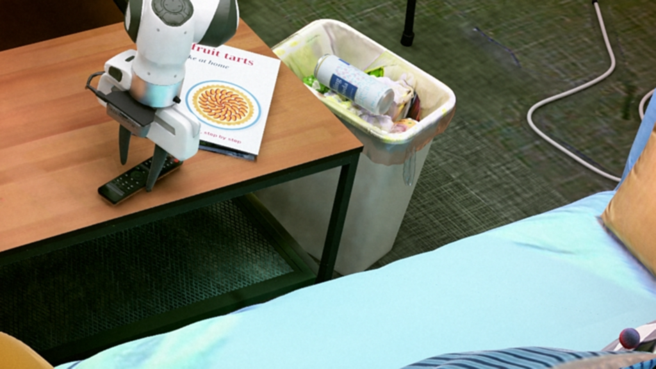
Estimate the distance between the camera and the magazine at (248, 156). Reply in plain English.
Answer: Roughly 445 centimeters.
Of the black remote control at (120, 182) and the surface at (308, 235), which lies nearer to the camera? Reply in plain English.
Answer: That would be the black remote control at (120, 182).
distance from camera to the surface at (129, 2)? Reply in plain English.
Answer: That's 423 centimeters.
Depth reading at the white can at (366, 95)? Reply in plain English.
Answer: 480 centimeters.
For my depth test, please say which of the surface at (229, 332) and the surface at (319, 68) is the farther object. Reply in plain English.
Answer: Probably the surface at (319, 68).
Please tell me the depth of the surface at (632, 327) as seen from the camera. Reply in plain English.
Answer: About 435 centimeters from the camera.
